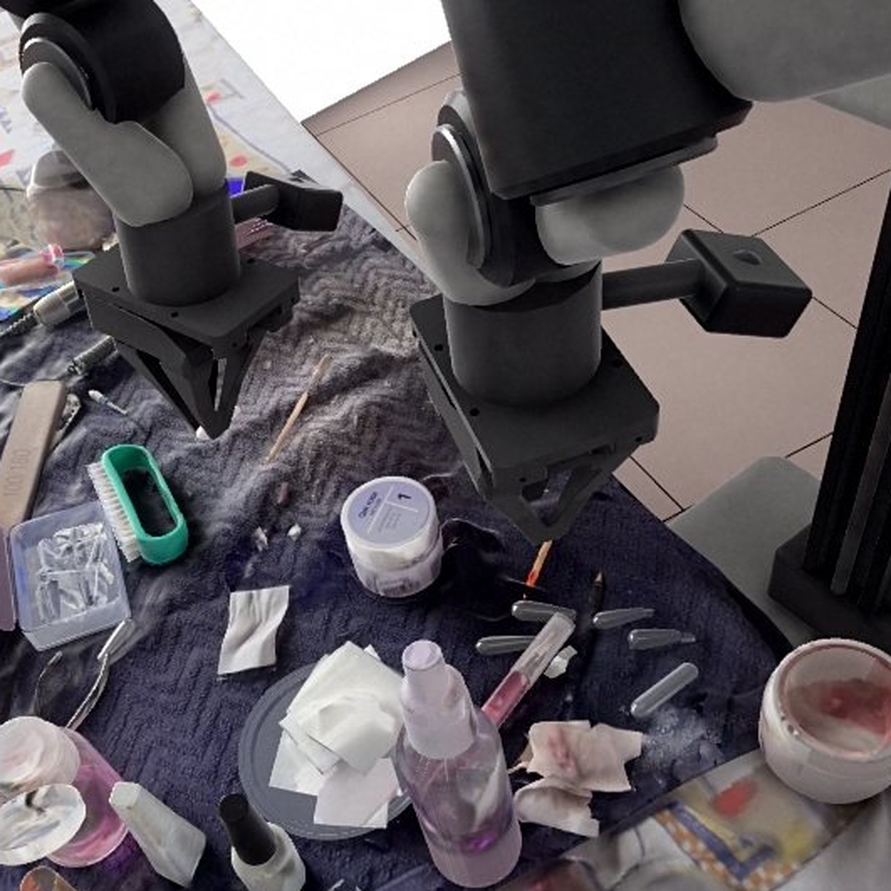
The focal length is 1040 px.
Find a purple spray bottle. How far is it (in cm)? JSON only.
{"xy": [470, 831], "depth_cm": 42.9}
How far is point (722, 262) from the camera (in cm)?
38.9
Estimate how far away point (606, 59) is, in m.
0.22
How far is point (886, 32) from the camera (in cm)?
20.3
